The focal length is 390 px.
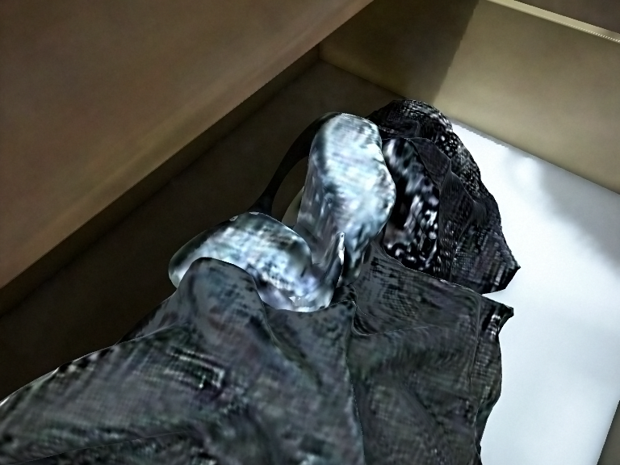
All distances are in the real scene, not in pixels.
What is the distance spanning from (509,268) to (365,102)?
26.5 centimetres

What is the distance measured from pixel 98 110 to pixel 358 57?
1.464 ft

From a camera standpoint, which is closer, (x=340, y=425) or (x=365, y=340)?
(x=340, y=425)

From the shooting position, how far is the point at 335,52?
0.515m

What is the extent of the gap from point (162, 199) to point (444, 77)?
0.342 metres

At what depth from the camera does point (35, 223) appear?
0.375ft

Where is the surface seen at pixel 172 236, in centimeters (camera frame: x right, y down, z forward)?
(-13.9, 0.4, 39.1)

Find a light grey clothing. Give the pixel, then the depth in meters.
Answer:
[334, 257], 0.195 meters

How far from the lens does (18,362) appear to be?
0.328 meters

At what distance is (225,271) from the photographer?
0.186m

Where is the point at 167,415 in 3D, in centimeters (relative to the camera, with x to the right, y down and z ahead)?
(-5.6, 7.2, 15.3)

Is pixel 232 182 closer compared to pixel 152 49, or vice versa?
pixel 152 49

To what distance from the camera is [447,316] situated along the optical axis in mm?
226

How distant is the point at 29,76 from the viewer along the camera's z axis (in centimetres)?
9.3

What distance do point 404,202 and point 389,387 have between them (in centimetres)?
14.2

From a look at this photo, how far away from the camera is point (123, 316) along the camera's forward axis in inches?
13.68

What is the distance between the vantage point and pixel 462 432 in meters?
0.215

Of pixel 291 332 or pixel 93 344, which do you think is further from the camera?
pixel 93 344
